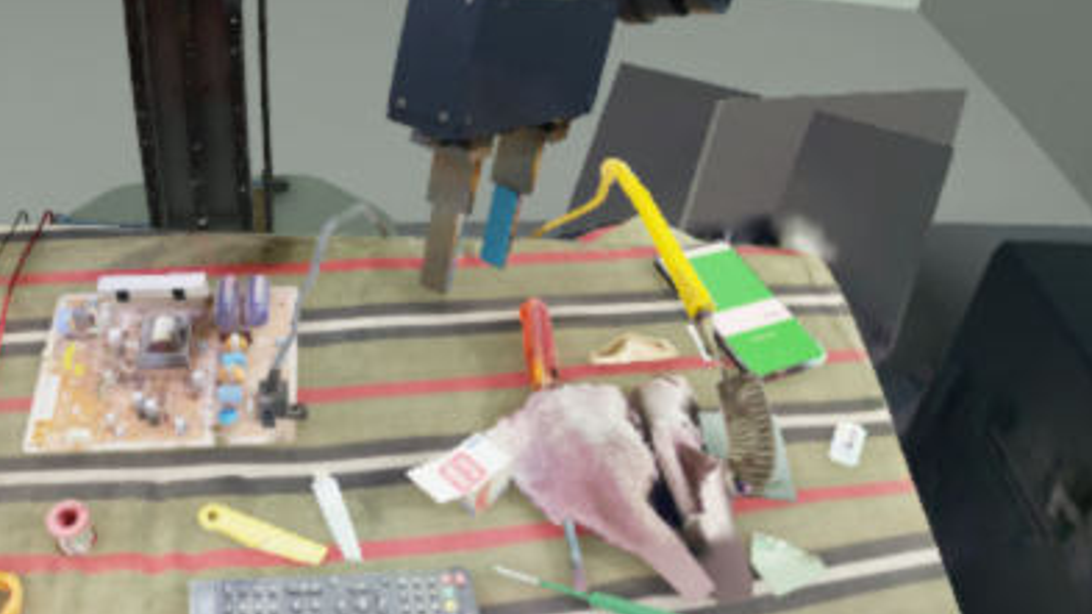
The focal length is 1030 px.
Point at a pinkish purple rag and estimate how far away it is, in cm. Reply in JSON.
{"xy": [626, 432], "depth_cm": 69.9}
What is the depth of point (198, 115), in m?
1.19
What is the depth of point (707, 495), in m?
0.67
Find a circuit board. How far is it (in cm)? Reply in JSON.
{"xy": [176, 348], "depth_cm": 69.2}
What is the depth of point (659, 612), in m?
0.61
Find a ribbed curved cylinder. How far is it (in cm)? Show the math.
Position in the image: (746, 462)
Opposite edges: (725, 378), (758, 496)
Span in the image = sqrt((758 - 725)**2 + (496 - 378)**2) = 123 px
Real span ~ 8.2 cm
Depth = focal length * real span / span in the image = 1030 * 8.2 / 123 = 68.7 cm
